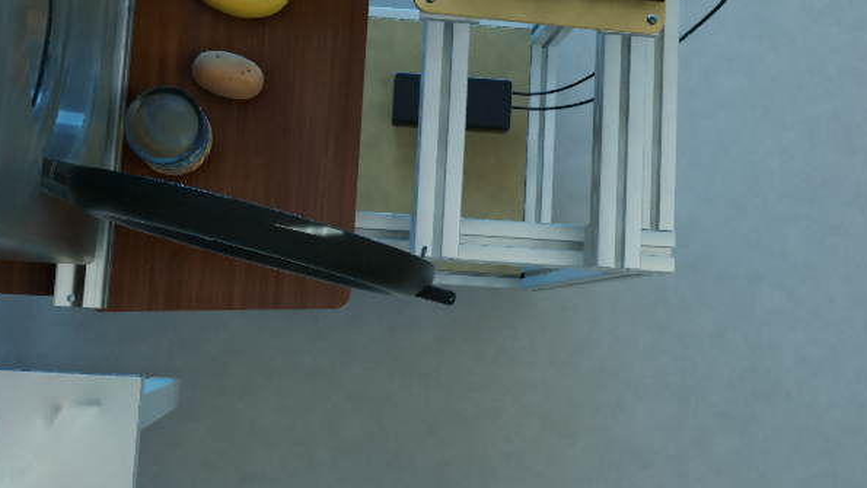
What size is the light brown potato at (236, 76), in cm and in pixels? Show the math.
Physical span ≈ 5.9 cm
Endpoints: (194, 65), (262, 84)
Span in the image = √((262 - 194)² + (84 - 65)²) = 71 px
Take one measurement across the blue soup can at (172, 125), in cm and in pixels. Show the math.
Physical span ≈ 6.1 cm
Endpoints: (141, 157), (196, 102)
Span in the image = √((196 - 141)² + (157 - 102)²) = 78 px
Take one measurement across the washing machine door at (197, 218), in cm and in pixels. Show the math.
Physical span ≈ 23.8 cm
Endpoints: (68, 186), (434, 279)
Span in the image = √((434 - 68)² + (279 - 186)²) = 378 px
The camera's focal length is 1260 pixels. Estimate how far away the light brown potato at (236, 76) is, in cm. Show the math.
Distance = focal length · physical span / span in the image = 1260 · 5.9 / 71 = 104.7 cm
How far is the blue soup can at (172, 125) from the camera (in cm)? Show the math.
Distance = focal length · physical span / span in the image = 1260 · 6.1 / 78 = 98.5 cm
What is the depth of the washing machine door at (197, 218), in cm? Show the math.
Distance = focal length · physical span / span in the image = 1260 · 23.8 / 378 = 79.3 cm
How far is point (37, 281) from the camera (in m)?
1.05
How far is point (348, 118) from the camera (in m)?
1.10
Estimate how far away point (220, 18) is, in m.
1.10
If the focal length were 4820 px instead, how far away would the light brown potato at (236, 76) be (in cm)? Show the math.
Distance = focal length · physical span / span in the image = 4820 · 5.9 / 71 = 400.5 cm
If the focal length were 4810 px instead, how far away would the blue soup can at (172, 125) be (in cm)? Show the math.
Distance = focal length · physical span / span in the image = 4810 · 6.1 / 78 = 376.2 cm
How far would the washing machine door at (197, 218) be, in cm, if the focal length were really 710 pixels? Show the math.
Distance = focal length · physical span / span in the image = 710 · 23.8 / 378 = 44.7 cm
